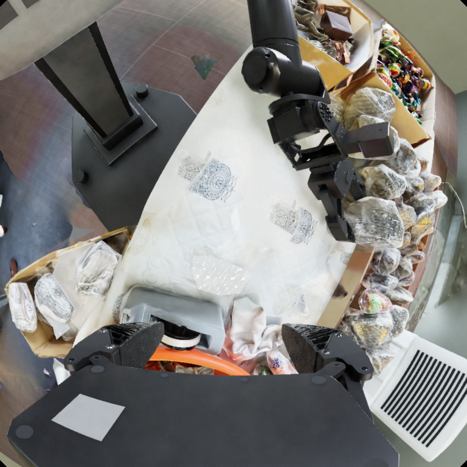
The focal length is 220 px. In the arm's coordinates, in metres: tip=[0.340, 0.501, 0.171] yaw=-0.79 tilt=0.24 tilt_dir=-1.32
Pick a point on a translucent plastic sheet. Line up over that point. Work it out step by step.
Translucent plastic sheet: pixel (215, 273)
Spot straight below the gripper: (201, 264)
Error right in the image ≈ 0.027 m
Error up in the image ≈ -0.018 m
Image right, in the arm's axes = (cos(yaw), sin(yaw)) = (cos(-0.79), sin(-0.79)) = (0.704, -0.710)
Image up, in the arm's axes = (-sin(yaw), cos(yaw)) = (0.710, 0.704)
Move = error right · image right + error up · image up = 0.027 · (0.704, -0.710) + (-0.018) · (0.710, 0.704) = (0.006, -0.032) m
Goal = tip + move = (0.340, 0.501) + (0.006, -0.032) = (0.346, 0.469) m
Distance to move = √(0.006² + (-0.032)²) = 0.033 m
Lined up before moving (within 0.02 m)? 0.033 ≥ 0.02, so no
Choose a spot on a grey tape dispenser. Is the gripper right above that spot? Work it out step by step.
Grey tape dispenser: pixel (210, 322)
Spot straight below the gripper: (201, 264)
Error right in the image ≈ 0.007 m
Error up in the image ≈ -0.090 m
Image right, in the arm's axes = (cos(yaw), sin(yaw)) = (cos(-0.79), sin(-0.79)) = (0.704, -0.710)
Image up, in the arm's axes = (-sin(yaw), cos(yaw)) = (0.710, 0.704)
Move = error right · image right + error up · image up = 0.007 · (0.704, -0.710) + (-0.090) · (0.710, 0.704) = (-0.059, -0.068) m
Goal = tip + move = (0.340, 0.501) + (-0.059, -0.068) = (0.281, 0.433) m
Distance to move = √((-0.059)² + (-0.068)²) = 0.090 m
Lined up (within 0.02 m)? 0.090 ≥ 0.02, so no
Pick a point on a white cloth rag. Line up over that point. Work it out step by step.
White cloth rag: pixel (252, 337)
Spot straight below the gripper: (201, 264)
Error right in the image ≈ 0.094 m
Error up in the image ≈ -0.149 m
Image right, in the arm's axes = (cos(yaw), sin(yaw)) = (cos(-0.79), sin(-0.79)) = (0.704, -0.710)
Image up, in the arm's axes = (-sin(yaw), cos(yaw)) = (0.710, 0.704)
Move = error right · image right + error up · image up = 0.094 · (0.704, -0.710) + (-0.149) · (0.710, 0.704) = (-0.040, -0.172) m
Goal = tip + move = (0.340, 0.501) + (-0.040, -0.172) = (0.300, 0.329) m
Distance to move = √((-0.040)² + (-0.172)²) = 0.177 m
Lined up before moving (within 0.02 m)? 0.177 ≥ 0.02, so no
